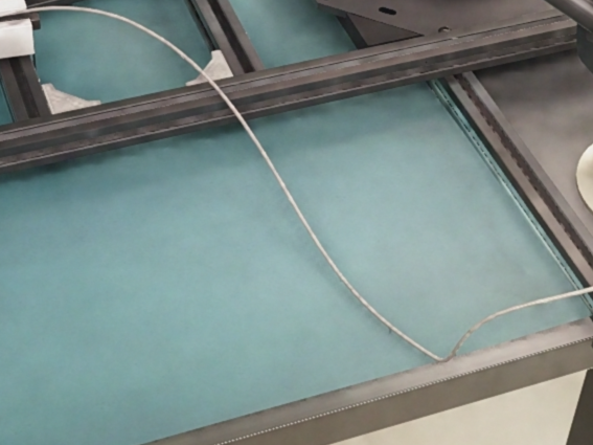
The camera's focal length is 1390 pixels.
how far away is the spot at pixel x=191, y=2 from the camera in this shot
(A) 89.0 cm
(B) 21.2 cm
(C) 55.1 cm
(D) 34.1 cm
(A) 89.0 cm
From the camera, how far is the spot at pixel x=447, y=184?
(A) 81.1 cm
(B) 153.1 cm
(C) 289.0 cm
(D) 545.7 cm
(A) 81.1 cm
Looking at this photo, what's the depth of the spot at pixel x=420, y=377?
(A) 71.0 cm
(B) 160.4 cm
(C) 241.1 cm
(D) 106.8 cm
(A) 71.0 cm
